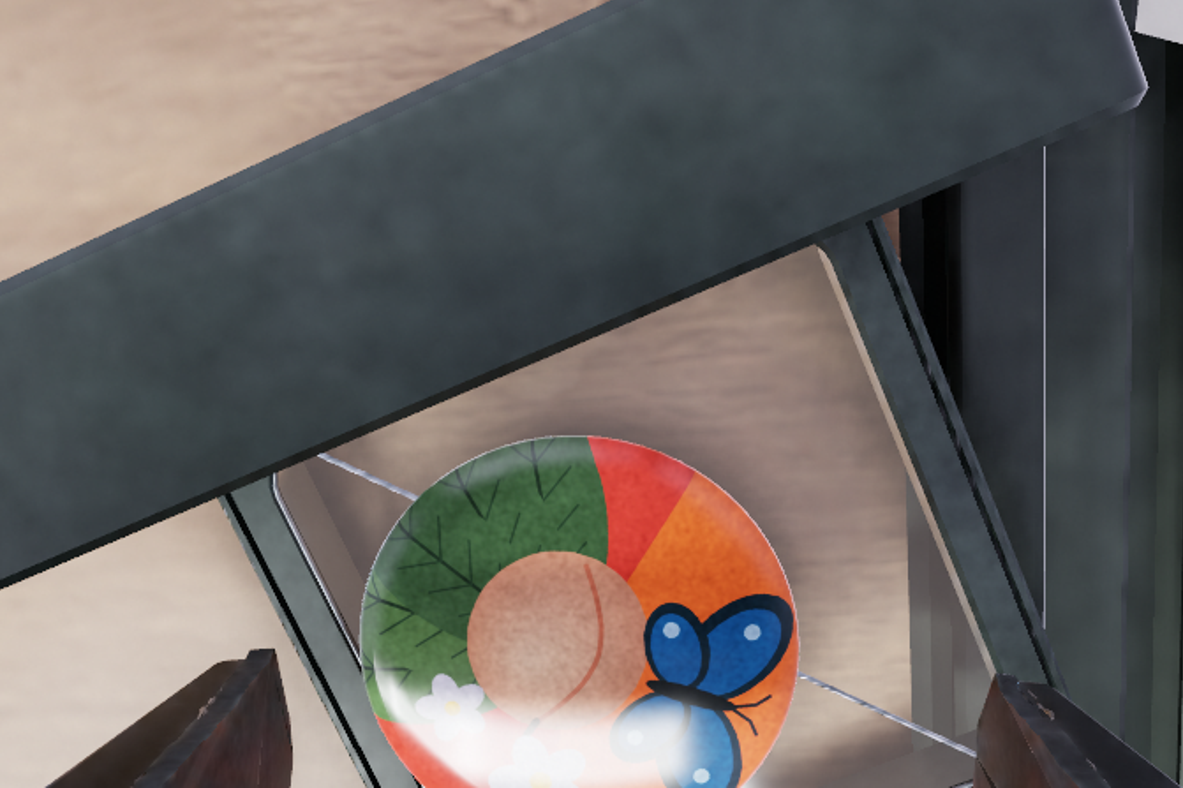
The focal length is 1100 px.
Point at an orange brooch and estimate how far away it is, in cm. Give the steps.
Pixel: (556, 584)
Edges: (361, 611), (794, 611)
Size in the image = 794 - 361 = 433 px
Actual size ≈ 4.2 cm
Depth = focal length × actual size / size in the image = 1100 × 4.2 / 433 = 10.7 cm
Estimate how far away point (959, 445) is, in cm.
10.5
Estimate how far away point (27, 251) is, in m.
0.12
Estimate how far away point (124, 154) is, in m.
0.11
